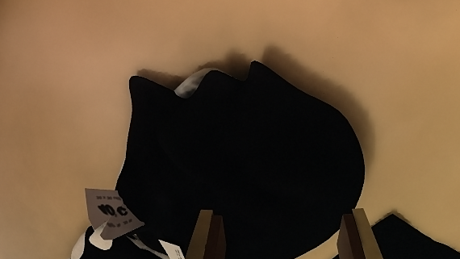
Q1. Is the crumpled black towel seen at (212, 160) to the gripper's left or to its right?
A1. Left

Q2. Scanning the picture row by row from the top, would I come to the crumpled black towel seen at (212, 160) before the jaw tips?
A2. Yes

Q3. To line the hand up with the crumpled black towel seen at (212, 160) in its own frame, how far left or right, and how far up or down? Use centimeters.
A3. Left by 4.2 cm; down by 4.2 cm

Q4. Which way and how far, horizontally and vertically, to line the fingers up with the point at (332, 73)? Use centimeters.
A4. Right by 4.2 cm; up by 0.0 cm

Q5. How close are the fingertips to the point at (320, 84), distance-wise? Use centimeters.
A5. 15.4 cm

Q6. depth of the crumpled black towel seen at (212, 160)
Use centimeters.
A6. 19.9 cm

